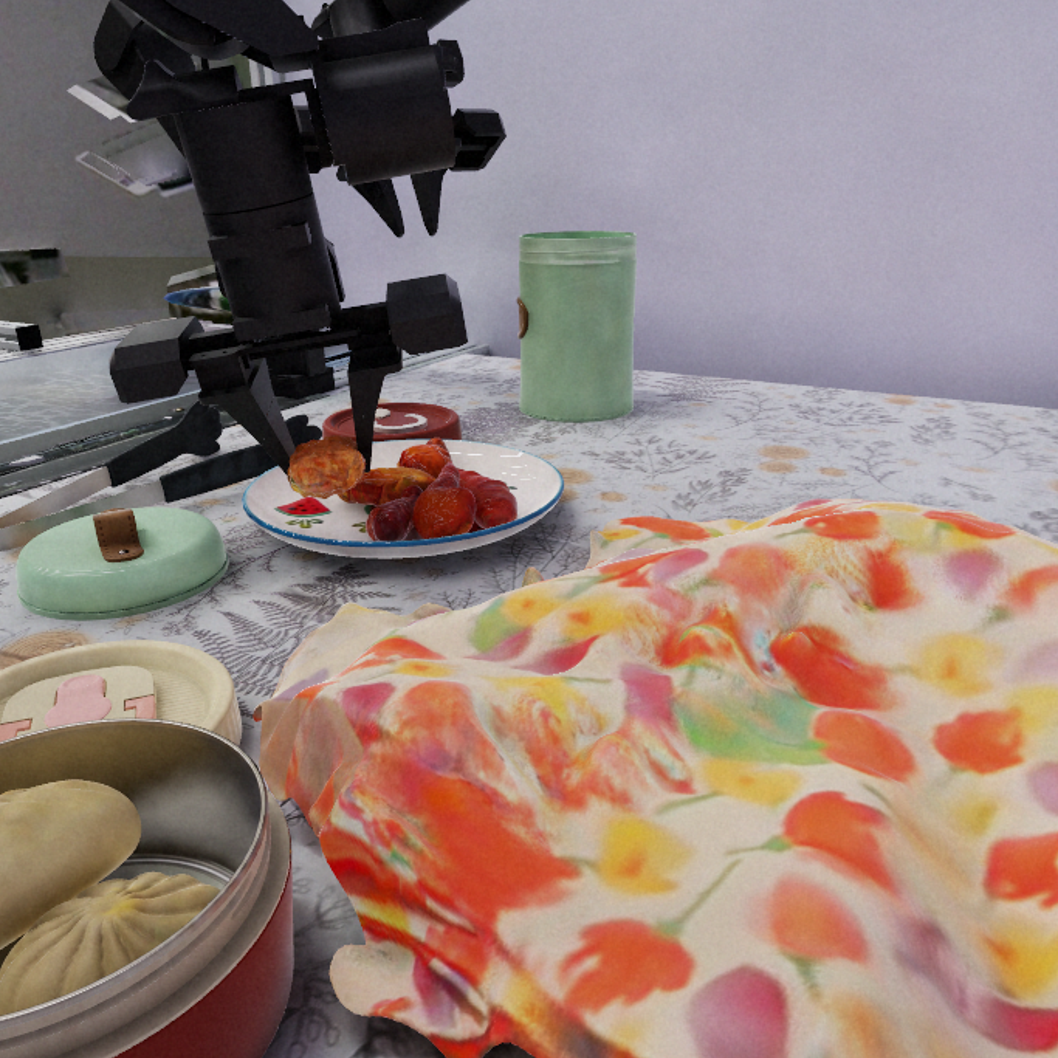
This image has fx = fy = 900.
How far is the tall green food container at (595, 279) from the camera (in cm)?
80.5
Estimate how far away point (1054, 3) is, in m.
0.770
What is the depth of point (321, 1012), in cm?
24.4
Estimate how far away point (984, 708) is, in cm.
33.0
